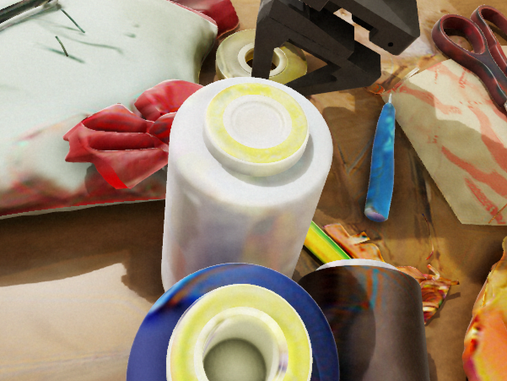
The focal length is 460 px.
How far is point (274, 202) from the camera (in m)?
0.119
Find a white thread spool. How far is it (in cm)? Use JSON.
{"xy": [218, 203], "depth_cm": 11.8}
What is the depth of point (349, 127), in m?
0.286
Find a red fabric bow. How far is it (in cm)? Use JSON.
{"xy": [125, 156], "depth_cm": 17.4}
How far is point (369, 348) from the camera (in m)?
0.159
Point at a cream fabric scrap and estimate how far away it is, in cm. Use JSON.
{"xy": [488, 146], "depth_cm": 29.6}
